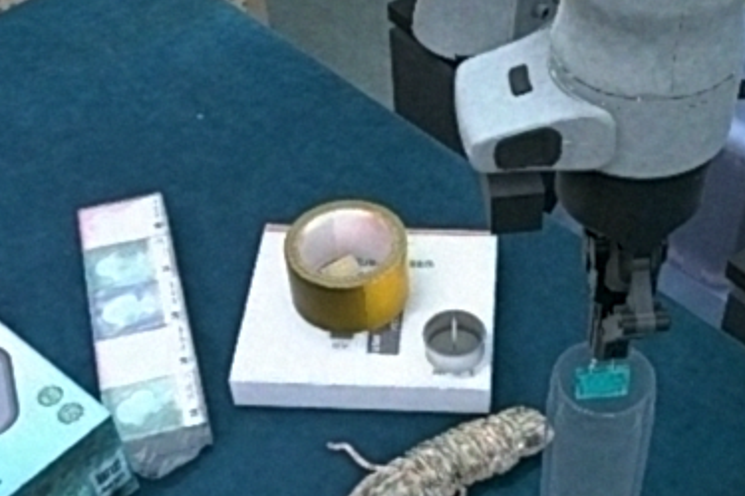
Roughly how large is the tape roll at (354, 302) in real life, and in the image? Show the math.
Physical size ≈ 11.4 cm
Edges: (343, 200), (351, 333)
Size in the image = √((351 − 343)² + (333 − 200)²) = 133 px
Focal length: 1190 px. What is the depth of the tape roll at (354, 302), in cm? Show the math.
Distance from the camera = focal length × physical size ÷ size in the image = 1190 × 11.4 ÷ 133 = 102.0 cm
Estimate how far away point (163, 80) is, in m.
1.27
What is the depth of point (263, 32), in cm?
131.1
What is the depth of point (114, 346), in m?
0.98
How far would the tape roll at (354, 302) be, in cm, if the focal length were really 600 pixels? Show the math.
Distance from the camera = focal length × physical size ÷ size in the image = 600 × 11.4 ÷ 133 = 51.4 cm
